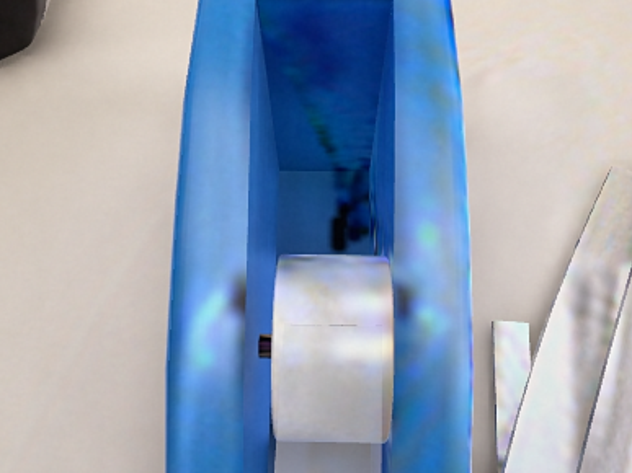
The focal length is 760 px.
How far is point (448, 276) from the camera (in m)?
0.151
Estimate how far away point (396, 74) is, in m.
0.155
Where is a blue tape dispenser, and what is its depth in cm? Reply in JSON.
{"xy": [311, 442], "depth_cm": 13.1}
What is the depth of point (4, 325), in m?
0.239
